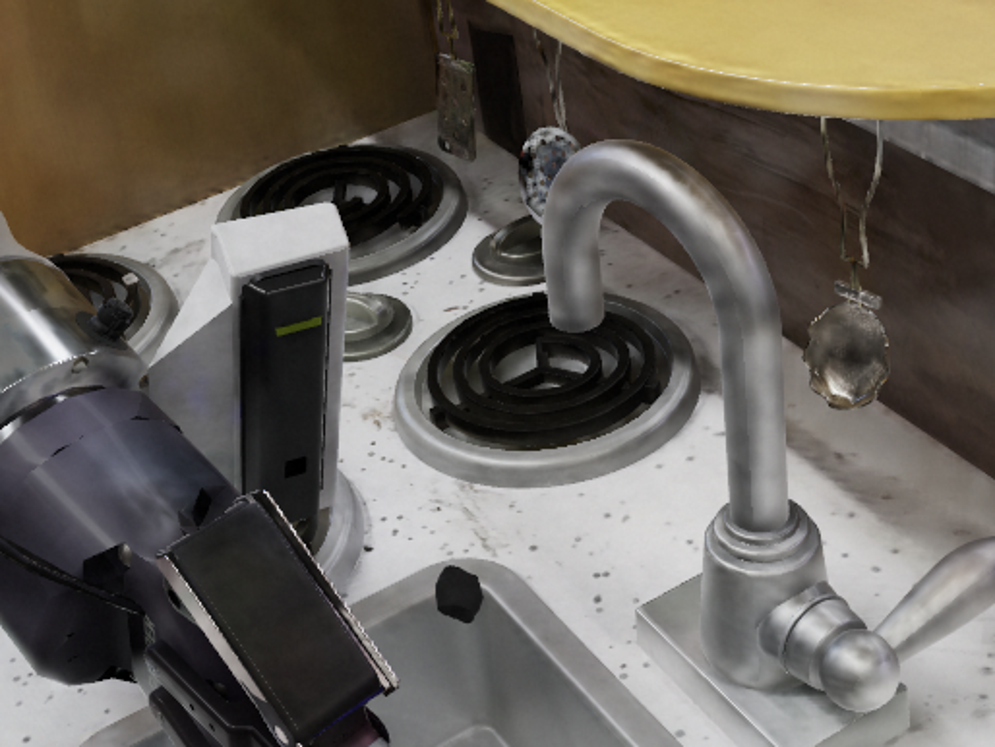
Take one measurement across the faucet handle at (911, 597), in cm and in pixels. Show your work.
Physical size ≈ 7.1 cm
Endpoints: (814, 686), (977, 538)
Apparent size = √((977 − 814)² + (686 − 538)²) = 220 px
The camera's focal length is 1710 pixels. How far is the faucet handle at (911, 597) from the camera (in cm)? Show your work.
Depth = focal length × physical size ÷ apparent size = 1710 × 7.1 ÷ 220 = 55.2 cm
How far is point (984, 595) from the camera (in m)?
0.54
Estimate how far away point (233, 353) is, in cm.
51.4
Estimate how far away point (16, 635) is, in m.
0.47
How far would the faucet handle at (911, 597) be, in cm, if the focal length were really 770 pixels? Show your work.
Depth = focal length × physical size ÷ apparent size = 770 × 7.1 ÷ 220 = 24.9 cm
